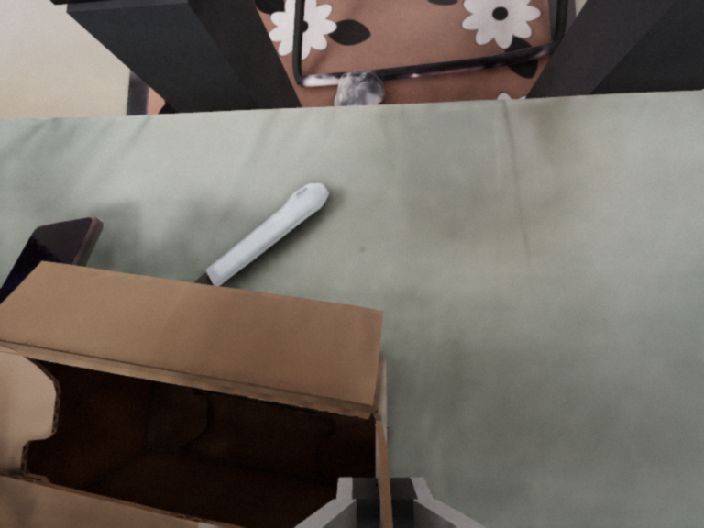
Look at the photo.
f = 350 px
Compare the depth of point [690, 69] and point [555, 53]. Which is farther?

Point [555, 53]

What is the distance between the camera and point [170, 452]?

Approximately 291 mm

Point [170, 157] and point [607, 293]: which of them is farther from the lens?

Point [170, 157]

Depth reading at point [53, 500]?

Approximately 149 mm

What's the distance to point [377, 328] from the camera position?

Approximately 167 mm

